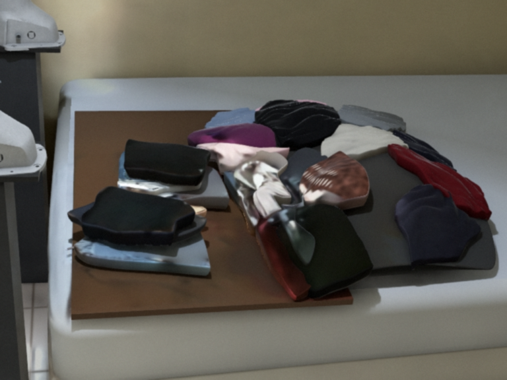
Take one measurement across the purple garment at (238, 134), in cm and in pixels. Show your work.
Physical span ~ 23.7 cm
Endpoints: (189, 134), (274, 135)
Span in pixels = sqrt((274 - 189)**2 + (135 - 134)**2) = 85 px
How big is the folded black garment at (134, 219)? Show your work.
Physical span ~ 23.2 cm
Endpoints: (87, 210), (182, 229)
Span in pixels = sqrt((182 - 87)**2 + (229 - 210)**2) = 97 px
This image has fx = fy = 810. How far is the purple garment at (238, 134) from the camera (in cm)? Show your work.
Depth = focal length * physical span / span in pixels = 810 * 23.7 / 85 = 225.8 cm
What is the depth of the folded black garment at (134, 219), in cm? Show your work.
Depth = focal length * physical span / span in pixels = 810 * 23.2 / 97 = 193.7 cm
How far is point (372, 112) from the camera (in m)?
2.484
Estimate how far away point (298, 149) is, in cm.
227.3
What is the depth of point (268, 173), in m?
2.137
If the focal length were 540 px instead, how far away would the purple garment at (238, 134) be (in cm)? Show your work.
Depth = focal length * physical span / span in pixels = 540 * 23.7 / 85 = 150.6 cm
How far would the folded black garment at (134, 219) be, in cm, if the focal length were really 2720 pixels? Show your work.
Depth = focal length * physical span / span in pixels = 2720 * 23.2 / 97 = 650.6 cm
